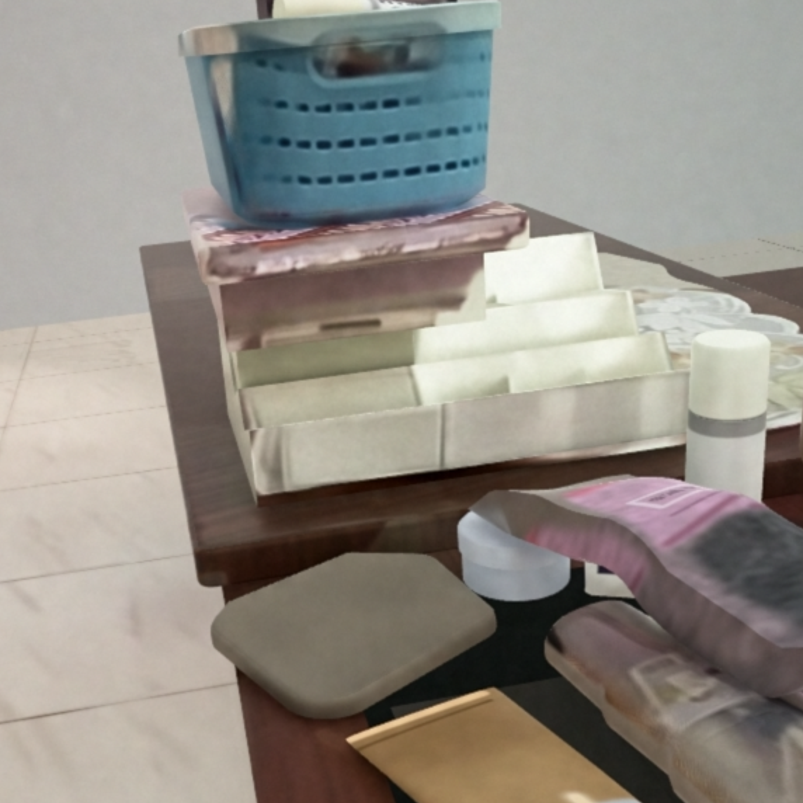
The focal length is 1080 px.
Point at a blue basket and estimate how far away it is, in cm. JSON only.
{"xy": [353, 47], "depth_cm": 50.5}
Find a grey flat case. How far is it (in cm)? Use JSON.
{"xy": [312, 636], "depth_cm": 48.8}
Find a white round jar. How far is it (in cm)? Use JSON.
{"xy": [497, 584], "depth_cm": 52.4}
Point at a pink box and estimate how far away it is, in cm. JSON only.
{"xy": [281, 305], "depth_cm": 57.3}
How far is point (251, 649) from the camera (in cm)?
48.5
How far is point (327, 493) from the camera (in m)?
0.60
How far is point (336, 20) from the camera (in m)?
0.50
